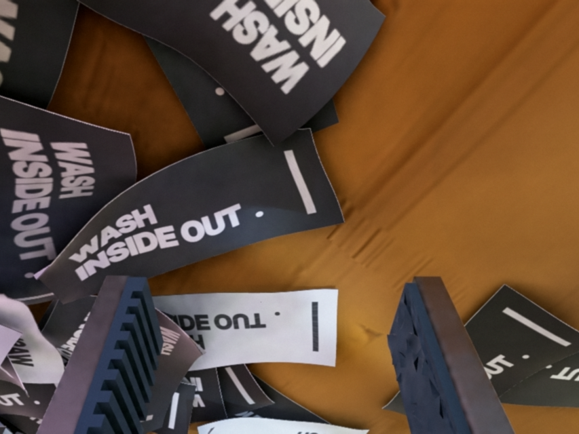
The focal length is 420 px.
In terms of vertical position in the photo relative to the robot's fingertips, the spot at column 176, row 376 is further down.
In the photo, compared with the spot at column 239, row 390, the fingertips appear higher.
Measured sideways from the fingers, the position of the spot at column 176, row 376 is 3.9 cm left.
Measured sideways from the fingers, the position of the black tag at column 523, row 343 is 9.8 cm right.
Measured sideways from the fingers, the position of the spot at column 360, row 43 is 2.2 cm right.
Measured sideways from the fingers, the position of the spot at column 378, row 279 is 3.9 cm right.
